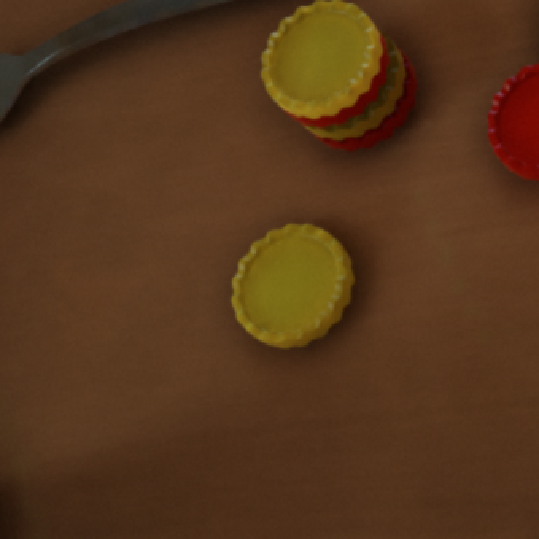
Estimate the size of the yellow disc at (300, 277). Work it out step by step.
Physical size ≈ 3.2 cm
Opposite edges: (248, 330), (336, 241)
Apparent size = √((336 - 248)² + (330 - 241)²) = 125 px
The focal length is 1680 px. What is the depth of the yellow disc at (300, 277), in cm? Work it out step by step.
Distance = focal length · physical size / apparent size = 1680 · 3.2 / 125 = 43.0 cm
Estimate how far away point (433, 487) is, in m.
0.395
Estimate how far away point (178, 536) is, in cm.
41.3
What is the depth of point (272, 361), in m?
0.425
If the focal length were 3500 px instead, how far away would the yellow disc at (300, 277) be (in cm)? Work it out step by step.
Distance = focal length · physical size / apparent size = 3500 · 3.2 / 125 = 89.6 cm
